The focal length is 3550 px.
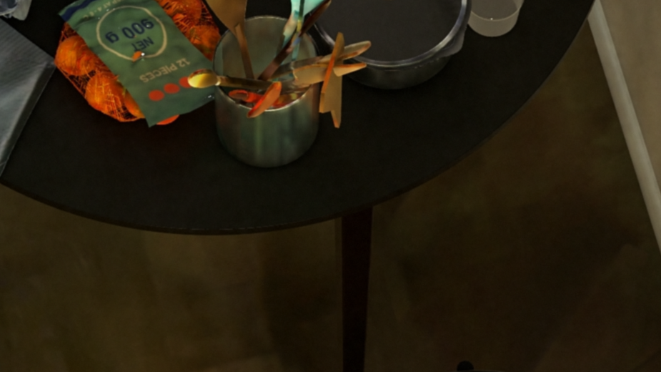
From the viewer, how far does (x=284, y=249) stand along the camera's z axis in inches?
206.92

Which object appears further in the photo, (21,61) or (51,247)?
(51,247)

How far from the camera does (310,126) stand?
175.56 inches

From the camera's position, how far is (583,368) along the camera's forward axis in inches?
203.74

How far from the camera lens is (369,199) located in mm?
4479

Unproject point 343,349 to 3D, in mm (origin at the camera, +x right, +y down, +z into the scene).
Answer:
(18, 228, 4960)

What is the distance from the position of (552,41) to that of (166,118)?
516 millimetres

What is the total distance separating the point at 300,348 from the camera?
5.185m

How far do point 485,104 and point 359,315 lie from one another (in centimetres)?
45.7

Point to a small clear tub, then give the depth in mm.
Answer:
(500, 8), 4535 mm

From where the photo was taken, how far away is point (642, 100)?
17.094 feet

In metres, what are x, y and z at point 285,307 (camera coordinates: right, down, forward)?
(-0.066, 0.178, 5.214)

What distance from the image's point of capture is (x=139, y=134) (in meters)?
4.517

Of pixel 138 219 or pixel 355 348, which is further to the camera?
pixel 355 348

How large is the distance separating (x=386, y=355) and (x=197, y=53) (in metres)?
0.839

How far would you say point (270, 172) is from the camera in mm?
4495

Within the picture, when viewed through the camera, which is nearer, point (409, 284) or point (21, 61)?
point (21, 61)

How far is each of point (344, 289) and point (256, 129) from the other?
440 mm
